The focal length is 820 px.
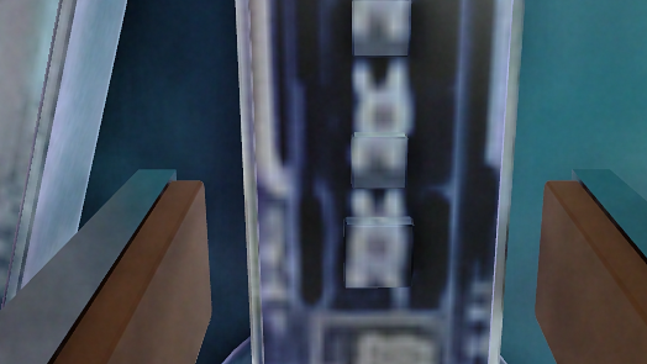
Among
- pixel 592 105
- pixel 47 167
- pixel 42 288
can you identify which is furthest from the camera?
pixel 592 105

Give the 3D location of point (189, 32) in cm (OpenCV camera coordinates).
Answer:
(-1.7, -1.9, 10.7)

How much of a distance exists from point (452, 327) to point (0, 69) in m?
0.05

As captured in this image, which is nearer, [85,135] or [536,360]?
[85,135]

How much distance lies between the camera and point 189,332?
2.91 inches

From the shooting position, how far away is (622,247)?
0.06 meters

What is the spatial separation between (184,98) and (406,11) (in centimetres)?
4.9

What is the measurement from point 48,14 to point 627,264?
51 mm

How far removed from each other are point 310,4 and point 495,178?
0.076ft

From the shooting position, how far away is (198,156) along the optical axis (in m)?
0.12

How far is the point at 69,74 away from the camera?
0.08 metres

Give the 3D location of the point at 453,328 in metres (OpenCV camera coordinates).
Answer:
(0.013, 0.015, 0.081)

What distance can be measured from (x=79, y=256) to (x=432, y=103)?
33 mm

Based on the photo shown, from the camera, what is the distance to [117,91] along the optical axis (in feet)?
0.36

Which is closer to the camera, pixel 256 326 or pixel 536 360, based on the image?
pixel 256 326

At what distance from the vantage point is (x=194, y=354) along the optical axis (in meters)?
0.08

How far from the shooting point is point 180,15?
0.348 feet

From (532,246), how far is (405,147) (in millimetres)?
53

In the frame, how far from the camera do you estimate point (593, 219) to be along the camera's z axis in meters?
0.07

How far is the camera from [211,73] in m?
0.11

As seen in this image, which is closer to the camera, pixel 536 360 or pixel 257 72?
pixel 257 72

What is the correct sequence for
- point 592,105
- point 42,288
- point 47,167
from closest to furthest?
point 42,288
point 47,167
point 592,105

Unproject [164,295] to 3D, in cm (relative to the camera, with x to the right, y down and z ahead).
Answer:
(-1.2, 0.9, 6.4)
